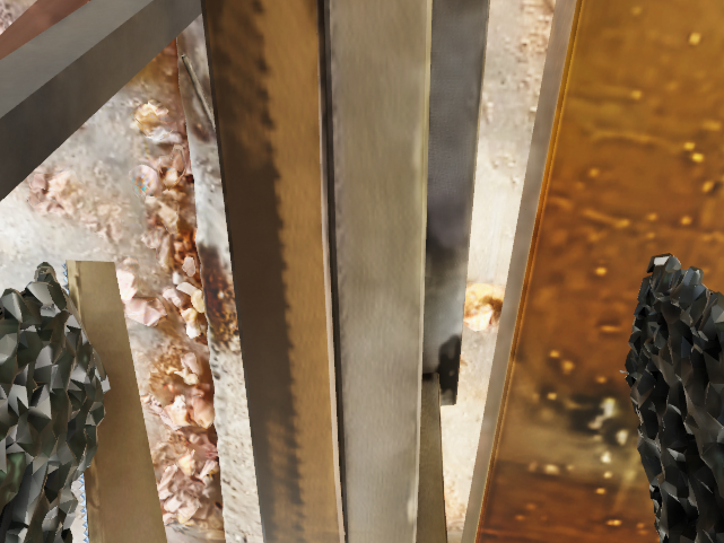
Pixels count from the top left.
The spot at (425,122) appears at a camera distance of 5.4 in.
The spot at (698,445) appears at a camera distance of 2.8 in.
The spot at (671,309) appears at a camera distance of 3.1 in.
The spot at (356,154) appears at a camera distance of 5.6 in.
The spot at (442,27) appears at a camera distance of 16.7 in.
